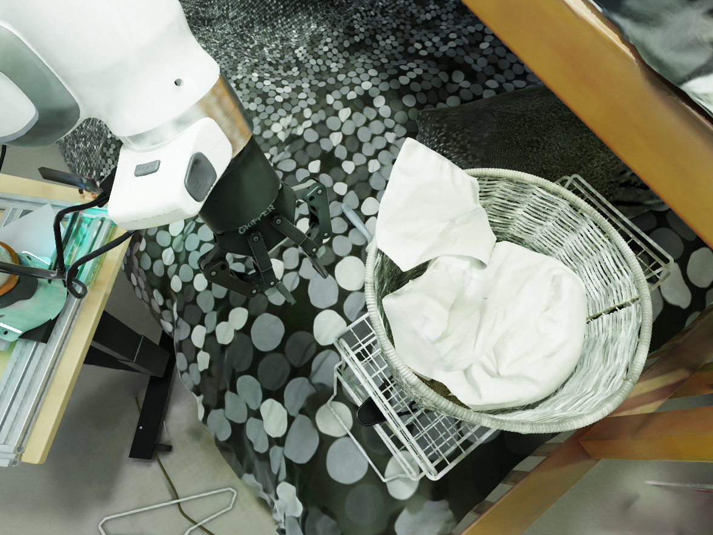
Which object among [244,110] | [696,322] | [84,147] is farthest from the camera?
[84,147]

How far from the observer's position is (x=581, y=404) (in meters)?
0.412

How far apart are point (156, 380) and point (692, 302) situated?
169.5cm

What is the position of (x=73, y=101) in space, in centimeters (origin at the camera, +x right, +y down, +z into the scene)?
(-17.7, -10.4, 27.7)

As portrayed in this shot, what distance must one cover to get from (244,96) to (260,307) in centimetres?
63.1

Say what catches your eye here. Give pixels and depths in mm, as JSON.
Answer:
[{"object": "white wire shelf rack", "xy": [377, 426], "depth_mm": 791}, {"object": "white cloth", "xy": [488, 337], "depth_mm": 496}]

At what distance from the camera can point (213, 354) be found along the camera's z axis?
3.519 ft

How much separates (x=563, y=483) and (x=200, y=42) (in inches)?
57.51

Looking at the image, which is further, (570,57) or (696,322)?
(696,322)

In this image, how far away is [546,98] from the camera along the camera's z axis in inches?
47.06

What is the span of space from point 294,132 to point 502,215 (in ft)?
2.773

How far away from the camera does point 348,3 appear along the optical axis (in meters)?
1.449

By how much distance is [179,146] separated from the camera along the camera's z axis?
28.8 cm

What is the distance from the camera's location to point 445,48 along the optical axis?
4.619ft

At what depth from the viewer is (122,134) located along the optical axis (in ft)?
0.962

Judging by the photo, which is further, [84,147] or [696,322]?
[84,147]

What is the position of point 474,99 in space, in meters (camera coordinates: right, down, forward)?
(0.356, -0.509, 1.336)

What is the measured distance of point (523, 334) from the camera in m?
0.454
